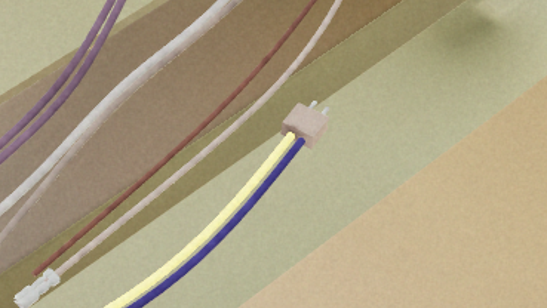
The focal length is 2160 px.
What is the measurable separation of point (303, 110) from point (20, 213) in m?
0.047

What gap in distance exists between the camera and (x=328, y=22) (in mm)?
345

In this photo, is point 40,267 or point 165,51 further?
point 165,51

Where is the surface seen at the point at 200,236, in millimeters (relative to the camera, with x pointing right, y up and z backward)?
(-10, -12, -310)

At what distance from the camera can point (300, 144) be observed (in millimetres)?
325

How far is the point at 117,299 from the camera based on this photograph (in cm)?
30.1

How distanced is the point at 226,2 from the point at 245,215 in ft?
0.149

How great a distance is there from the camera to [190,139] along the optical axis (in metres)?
0.324

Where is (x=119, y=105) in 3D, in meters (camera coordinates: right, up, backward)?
(-0.023, 0.007, -0.327)

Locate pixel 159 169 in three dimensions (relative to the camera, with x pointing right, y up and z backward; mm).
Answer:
(-17, -2, -319)

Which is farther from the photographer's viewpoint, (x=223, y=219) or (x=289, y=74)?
(x=289, y=74)

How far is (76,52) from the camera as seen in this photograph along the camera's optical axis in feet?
1.094

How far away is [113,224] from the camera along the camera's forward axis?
1.019 ft

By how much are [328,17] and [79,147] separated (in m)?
0.050

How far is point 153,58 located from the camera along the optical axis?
334 millimetres

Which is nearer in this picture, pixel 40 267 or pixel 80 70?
pixel 40 267

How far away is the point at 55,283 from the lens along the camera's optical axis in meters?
0.303

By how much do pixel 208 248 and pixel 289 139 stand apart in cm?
2.6

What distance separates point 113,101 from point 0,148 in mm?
20

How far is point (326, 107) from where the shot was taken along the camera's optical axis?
33.1 centimetres
